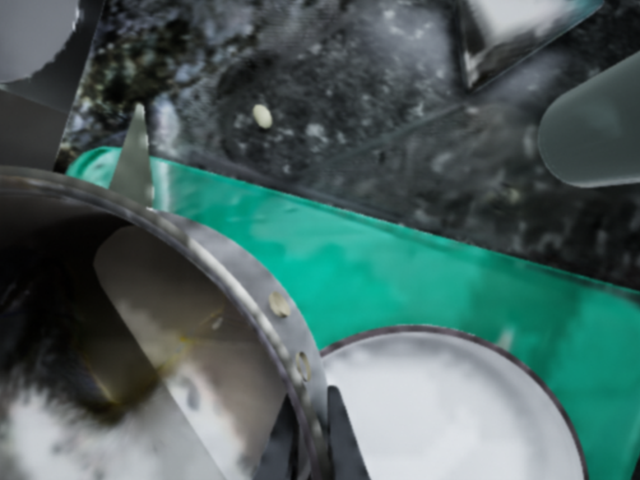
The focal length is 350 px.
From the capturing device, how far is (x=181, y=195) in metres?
0.213

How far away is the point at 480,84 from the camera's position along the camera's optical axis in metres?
0.203

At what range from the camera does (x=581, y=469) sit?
0.184m

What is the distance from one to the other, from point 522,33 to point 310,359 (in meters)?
0.212

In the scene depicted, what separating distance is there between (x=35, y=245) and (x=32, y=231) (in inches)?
0.45

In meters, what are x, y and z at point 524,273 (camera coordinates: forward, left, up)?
(0.213, -0.125, -0.021)

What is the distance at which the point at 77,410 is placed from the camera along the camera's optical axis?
168 mm

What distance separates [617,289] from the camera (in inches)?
8.36

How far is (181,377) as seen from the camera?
0.530 feet

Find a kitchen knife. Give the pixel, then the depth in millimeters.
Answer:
(137, 180), 211 millimeters

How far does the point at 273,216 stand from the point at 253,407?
106 mm

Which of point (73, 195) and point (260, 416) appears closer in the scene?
point (73, 195)

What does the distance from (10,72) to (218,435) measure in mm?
331

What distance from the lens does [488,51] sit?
201 millimetres

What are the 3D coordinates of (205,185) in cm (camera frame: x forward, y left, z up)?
(21.3, 7.0, 3.3)

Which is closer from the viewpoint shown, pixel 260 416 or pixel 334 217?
pixel 260 416

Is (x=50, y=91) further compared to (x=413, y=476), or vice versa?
(x=50, y=91)

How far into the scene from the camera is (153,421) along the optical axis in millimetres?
165
